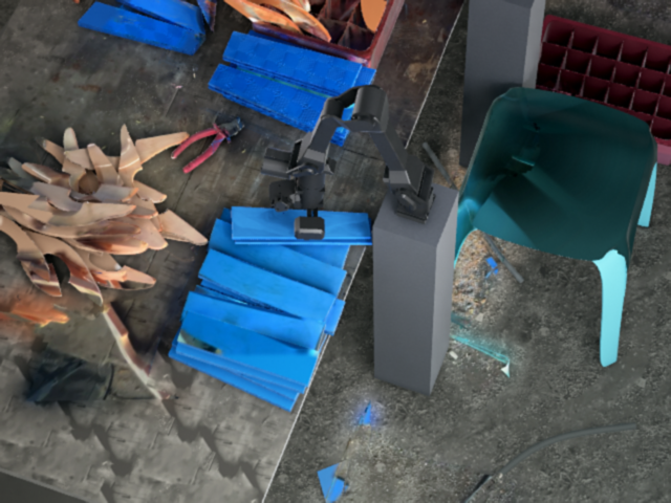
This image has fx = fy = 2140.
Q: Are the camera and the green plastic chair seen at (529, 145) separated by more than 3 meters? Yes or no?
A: yes
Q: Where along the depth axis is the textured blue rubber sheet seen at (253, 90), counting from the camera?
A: about 4.61 meters
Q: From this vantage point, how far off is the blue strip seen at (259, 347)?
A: about 4.37 meters
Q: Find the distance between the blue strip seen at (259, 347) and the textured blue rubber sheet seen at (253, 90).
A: about 0.59 meters
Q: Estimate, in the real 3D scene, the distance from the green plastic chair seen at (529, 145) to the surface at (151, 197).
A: about 0.88 meters
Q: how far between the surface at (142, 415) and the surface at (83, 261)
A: about 0.36 meters
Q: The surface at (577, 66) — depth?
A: about 5.45 meters
